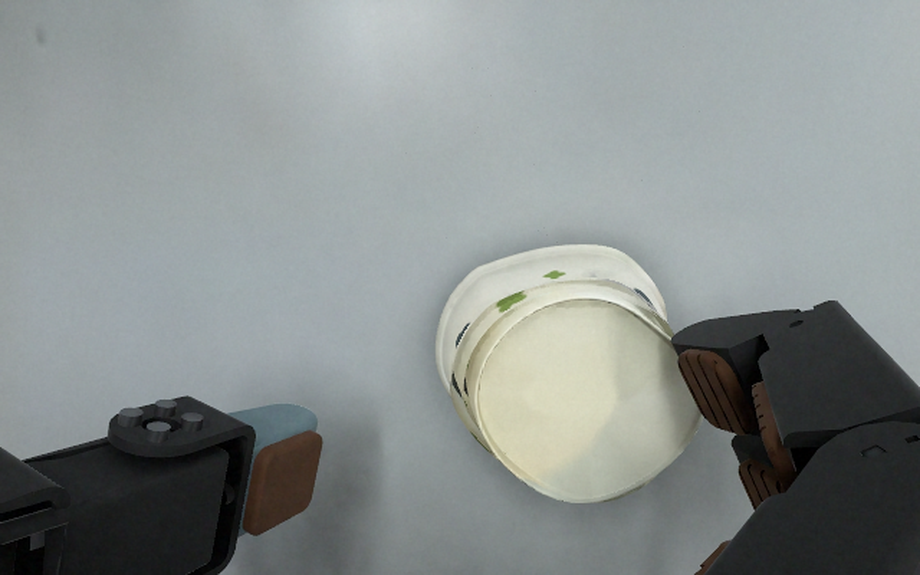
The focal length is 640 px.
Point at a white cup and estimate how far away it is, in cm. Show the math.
Pixel: (535, 329)
Edges: (522, 253), (607, 501)
Apparent span = sqrt((607 - 522)^2 + (501 - 253)^2) = 262 px
Actual span ≈ 7.0 cm
Distance from the camera = focal length * actual span / apparent span = 640 * 7.0 / 262 = 17.1 cm
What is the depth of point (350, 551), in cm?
20.9
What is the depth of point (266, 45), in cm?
17.0
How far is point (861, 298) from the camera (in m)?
0.186
